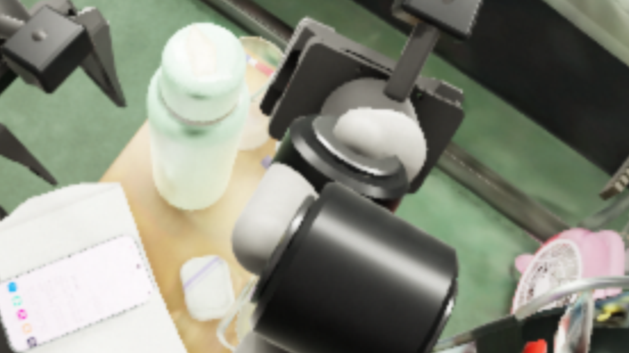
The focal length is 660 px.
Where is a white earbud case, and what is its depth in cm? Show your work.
Pixel: (199, 278)
Edges: (202, 257), (213, 318)
Size in pixels = √((213 - 202)² + (318 - 257)²) = 62 px
Real size ≈ 6.1 cm
Depth = focal length · real size / size in pixels = 660 · 6.1 / 62 = 64.9 cm
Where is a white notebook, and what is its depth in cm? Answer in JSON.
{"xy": [135, 338], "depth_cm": 57.7}
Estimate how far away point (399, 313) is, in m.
0.207
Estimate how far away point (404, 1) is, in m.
0.334
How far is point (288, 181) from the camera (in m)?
0.252
